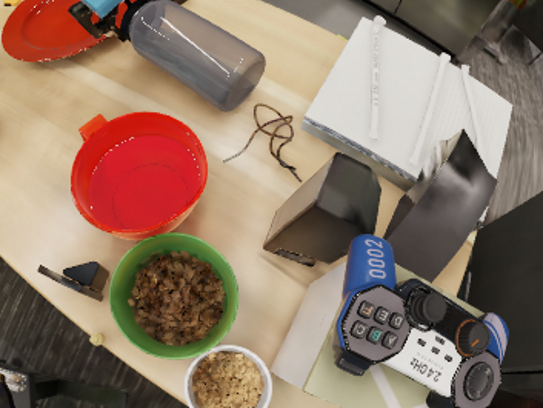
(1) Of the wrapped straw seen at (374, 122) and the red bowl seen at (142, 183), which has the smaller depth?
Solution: The red bowl is nearer the lens.
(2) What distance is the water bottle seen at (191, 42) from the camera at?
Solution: The water bottle seen at (191, 42) sits about 39.5 cm away.
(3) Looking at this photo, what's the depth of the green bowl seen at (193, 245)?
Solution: Depth: 34.5 cm.
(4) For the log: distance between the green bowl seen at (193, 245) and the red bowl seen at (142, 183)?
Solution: approx 9.2 cm
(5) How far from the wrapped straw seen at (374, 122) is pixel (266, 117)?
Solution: I'd say 14.3 cm.
